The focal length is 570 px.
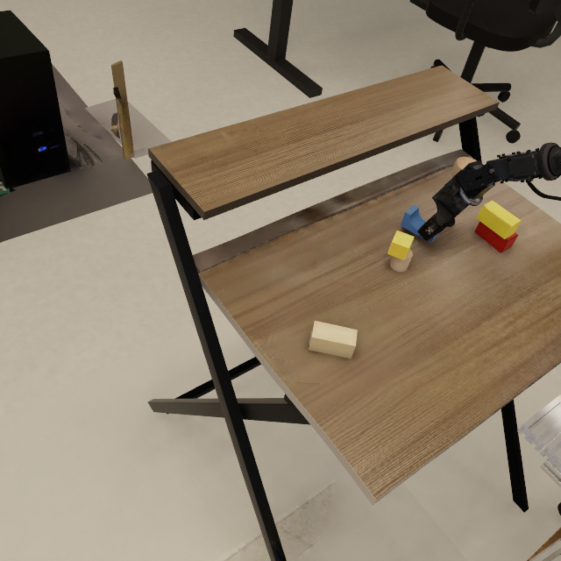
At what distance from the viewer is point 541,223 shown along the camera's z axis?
1.041 metres

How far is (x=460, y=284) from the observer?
0.910 meters

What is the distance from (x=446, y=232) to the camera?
99.1cm

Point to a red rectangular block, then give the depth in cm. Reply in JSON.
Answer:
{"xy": [482, 230], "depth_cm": 98.5}

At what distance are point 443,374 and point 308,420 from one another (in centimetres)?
20.4

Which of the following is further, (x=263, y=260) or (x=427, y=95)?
(x=427, y=95)

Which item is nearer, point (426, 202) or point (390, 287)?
point (390, 287)

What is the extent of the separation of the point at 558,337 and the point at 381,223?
1.079 ft

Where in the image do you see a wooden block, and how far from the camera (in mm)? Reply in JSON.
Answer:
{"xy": [323, 342], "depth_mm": 769}

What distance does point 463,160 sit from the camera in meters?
1.056

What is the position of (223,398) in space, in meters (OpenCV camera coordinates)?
(-0.090, 0.187, 0.908)

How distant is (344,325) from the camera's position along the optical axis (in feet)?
2.704

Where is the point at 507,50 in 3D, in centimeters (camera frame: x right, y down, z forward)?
(88.3, -89.3, 222.4)

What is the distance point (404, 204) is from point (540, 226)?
0.250 metres

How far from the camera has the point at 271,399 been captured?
33.21 inches

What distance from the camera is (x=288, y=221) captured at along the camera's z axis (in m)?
0.956

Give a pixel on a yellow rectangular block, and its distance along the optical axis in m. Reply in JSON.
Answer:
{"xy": [500, 223], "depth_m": 0.942}

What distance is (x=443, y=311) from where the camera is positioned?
2.842ft

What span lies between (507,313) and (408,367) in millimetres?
208

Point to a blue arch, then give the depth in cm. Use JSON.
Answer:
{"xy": [411, 219], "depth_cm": 95.6}

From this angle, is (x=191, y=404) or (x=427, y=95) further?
(x=191, y=404)
